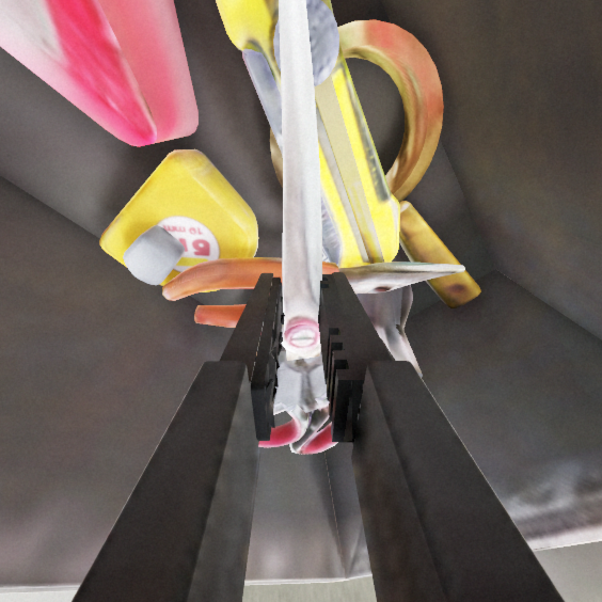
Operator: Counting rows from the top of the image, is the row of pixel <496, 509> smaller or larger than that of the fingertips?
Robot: Larger.
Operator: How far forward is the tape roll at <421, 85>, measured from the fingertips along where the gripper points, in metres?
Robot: 0.070 m.
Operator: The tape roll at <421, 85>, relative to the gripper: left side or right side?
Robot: Right.
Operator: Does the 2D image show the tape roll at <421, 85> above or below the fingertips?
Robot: Above.
